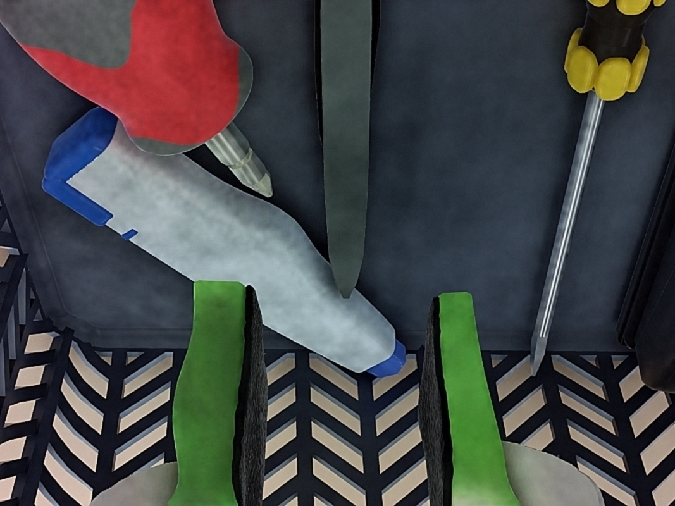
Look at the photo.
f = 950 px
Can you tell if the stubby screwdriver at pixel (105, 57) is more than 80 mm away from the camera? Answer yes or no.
Yes
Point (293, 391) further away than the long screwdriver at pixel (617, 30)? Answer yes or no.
Yes
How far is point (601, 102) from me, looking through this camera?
Looks like 194 mm.
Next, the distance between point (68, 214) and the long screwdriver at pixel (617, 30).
Around 137 mm.
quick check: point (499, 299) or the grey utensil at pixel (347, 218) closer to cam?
The grey utensil at pixel (347, 218) is in front.
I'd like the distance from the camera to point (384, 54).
Maybe 201 mm.
